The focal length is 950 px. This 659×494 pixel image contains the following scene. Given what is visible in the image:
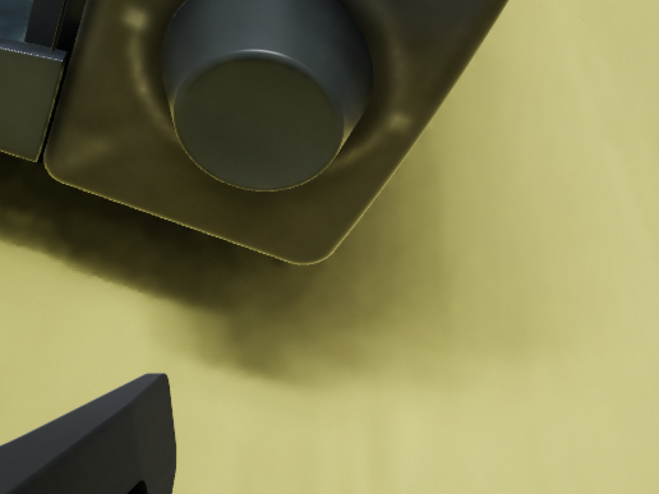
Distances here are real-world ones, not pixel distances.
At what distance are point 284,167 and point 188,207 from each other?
0.036m

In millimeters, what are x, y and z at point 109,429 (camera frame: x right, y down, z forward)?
(-22, 18, 98)

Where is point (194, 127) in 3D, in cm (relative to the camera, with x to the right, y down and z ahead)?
(-2.2, -2.0, 15.6)

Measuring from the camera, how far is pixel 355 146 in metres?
0.177

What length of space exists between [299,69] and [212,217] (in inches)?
2.06

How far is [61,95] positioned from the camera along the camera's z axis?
17.7 cm

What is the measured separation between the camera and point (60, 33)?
17.6 cm

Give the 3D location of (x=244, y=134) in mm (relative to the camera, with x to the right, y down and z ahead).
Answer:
(-14, -18, 157)

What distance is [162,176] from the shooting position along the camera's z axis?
0.185 m

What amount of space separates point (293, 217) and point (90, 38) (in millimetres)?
51

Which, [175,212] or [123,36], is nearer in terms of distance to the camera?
[123,36]

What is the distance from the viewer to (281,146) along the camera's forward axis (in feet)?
0.517

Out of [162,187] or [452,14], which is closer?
[452,14]

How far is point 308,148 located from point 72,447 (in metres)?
0.080

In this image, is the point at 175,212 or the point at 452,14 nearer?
the point at 452,14

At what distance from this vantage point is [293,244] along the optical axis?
0.194m

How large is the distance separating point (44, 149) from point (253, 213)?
0.143ft

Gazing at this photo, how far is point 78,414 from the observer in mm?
101

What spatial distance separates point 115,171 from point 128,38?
1.17 inches

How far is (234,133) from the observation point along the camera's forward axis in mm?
156

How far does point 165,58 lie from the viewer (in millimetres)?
161
